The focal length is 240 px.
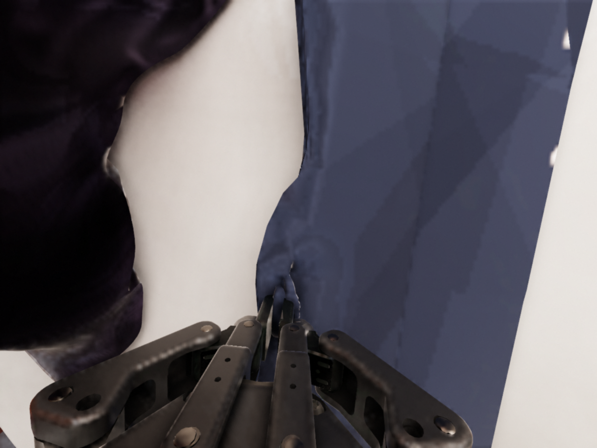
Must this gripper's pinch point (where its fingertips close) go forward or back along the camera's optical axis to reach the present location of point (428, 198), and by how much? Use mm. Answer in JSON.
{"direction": "forward", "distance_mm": 23}

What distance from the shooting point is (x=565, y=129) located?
19.0 centimetres

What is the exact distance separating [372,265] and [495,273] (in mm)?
107

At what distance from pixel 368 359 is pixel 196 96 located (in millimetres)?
217

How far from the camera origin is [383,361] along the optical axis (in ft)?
0.308

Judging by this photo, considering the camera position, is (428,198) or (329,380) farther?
(428,198)

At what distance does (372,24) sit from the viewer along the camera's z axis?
0.149 metres

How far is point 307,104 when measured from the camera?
14.6 centimetres

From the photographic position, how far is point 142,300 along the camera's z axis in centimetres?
21.0

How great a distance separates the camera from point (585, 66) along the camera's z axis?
7.22 inches

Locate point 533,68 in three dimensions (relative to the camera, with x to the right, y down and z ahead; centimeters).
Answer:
(17.2, -11.3, 17.3)

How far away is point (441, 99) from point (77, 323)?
0.296 meters

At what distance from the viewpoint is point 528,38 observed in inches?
6.70

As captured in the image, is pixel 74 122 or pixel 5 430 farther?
pixel 5 430

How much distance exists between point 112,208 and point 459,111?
0.877ft

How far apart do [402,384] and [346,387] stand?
0.033 meters

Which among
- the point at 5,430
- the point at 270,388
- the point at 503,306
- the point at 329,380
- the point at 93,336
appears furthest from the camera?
the point at 5,430

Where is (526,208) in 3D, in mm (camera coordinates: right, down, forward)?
(180, -12, 187)

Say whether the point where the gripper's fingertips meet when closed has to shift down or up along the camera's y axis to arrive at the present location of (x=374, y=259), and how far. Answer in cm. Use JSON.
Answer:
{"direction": "up", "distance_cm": 3.1}

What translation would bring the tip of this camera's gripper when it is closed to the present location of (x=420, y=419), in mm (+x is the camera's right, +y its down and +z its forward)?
(49, 0, -90)

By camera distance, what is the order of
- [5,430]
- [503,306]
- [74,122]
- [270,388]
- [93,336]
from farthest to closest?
[5,430]
[503,306]
[93,336]
[74,122]
[270,388]

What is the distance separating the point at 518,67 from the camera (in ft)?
0.566

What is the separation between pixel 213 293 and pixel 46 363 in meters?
0.136

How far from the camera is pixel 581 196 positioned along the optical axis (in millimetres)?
196

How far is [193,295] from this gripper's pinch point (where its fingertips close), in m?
0.101

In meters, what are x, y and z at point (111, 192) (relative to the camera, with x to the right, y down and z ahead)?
(-0.141, -0.023, 0.179)

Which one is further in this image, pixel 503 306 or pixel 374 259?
pixel 503 306
